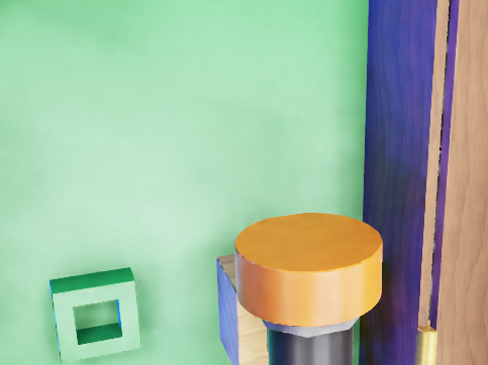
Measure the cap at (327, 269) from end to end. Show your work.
True span: about 3.2 cm
Edges: (235, 269), (381, 269)
Apparent span = 381 - 235 = 146 px
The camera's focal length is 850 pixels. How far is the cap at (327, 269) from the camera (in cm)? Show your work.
Depth = focal length * true span / apparent span = 850 * 3.2 / 146 = 18.6 cm
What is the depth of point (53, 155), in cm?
19.8
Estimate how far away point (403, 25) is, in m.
0.195
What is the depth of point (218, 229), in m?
0.221
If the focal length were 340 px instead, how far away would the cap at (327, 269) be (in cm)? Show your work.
Depth = focal length * true span / apparent span = 340 * 3.2 / 146 = 7.5 cm
